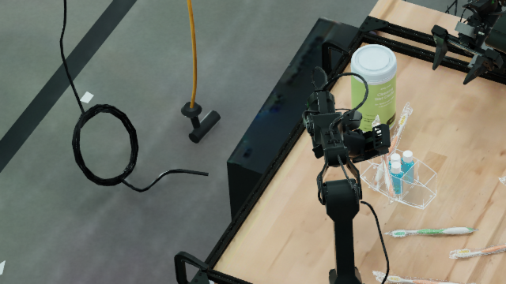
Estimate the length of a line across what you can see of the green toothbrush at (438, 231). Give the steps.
Real size ≈ 21.7 cm
Edges: (383, 233), (479, 230)
Size in pixels = √((479 - 383)² + (233 - 230)²) = 96 px
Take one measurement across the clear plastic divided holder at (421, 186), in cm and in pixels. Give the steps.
Real size ≈ 10.7 cm
Edges: (400, 201), (429, 166)
Size in pixels = √((429 - 400)² + (201 - 166)²) = 45 px
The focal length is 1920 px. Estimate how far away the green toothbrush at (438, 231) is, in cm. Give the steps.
Depth = focal length × real size / size in pixels = 1920 × 21.7 / 96 = 434.0 cm
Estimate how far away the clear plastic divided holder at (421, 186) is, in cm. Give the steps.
Depth = focal length × real size / size in pixels = 1920 × 10.7 / 45 = 456.5 cm
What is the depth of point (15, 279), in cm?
546.7
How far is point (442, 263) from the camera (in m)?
4.339
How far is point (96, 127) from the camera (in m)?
5.879
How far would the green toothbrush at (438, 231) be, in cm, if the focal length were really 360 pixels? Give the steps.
Depth = focal length × real size / size in pixels = 360 × 21.7 / 96 = 81.4 cm
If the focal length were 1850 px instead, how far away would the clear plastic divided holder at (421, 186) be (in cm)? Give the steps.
Depth = focal length × real size / size in pixels = 1850 × 10.7 / 45 = 439.9 cm
